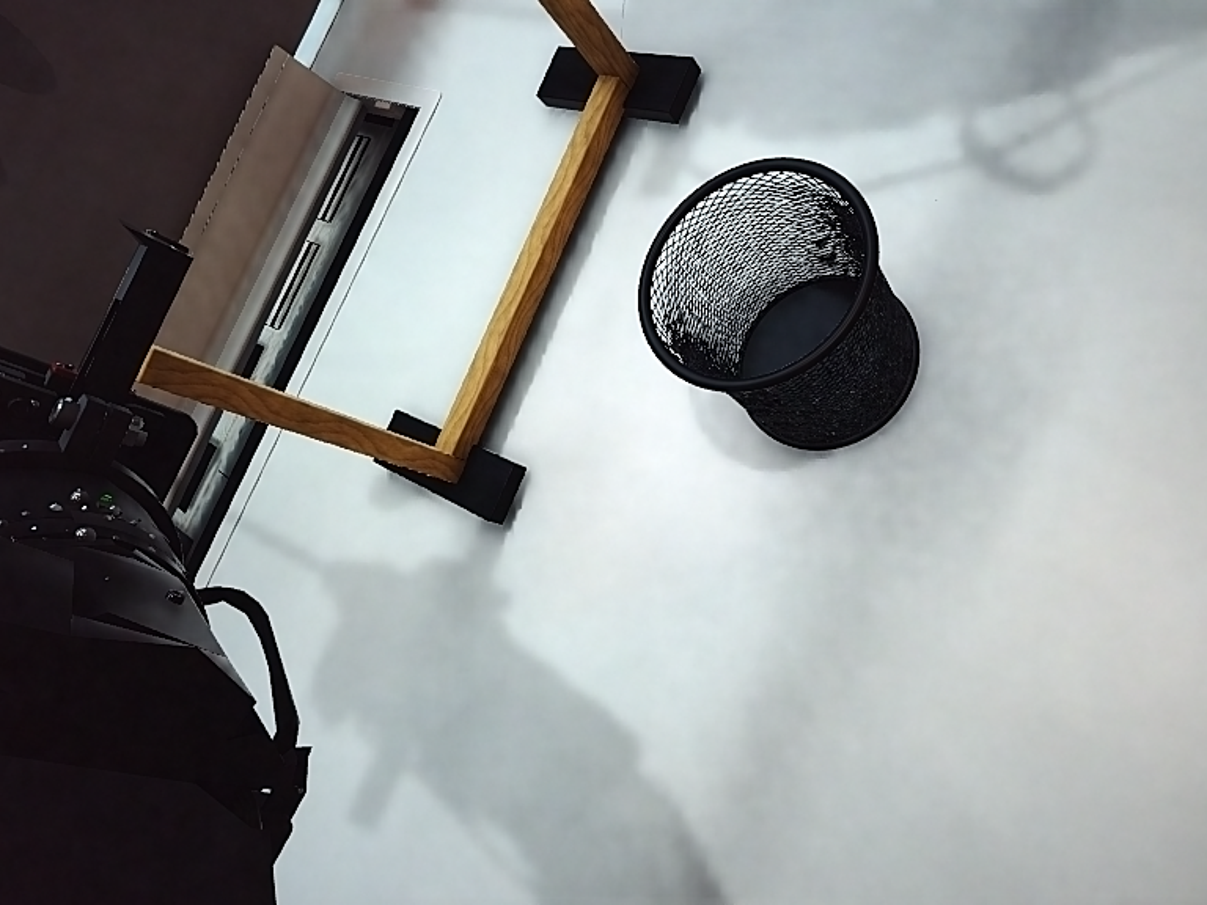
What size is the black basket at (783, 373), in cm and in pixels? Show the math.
Physical span ≈ 12.8 cm
Edges: (719, 174), (826, 450)
Span in pixels = √((826 - 719)² + (450 - 174)²) = 296 px
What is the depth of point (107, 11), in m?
0.518
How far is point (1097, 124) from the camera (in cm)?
35.2
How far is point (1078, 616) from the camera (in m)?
0.311
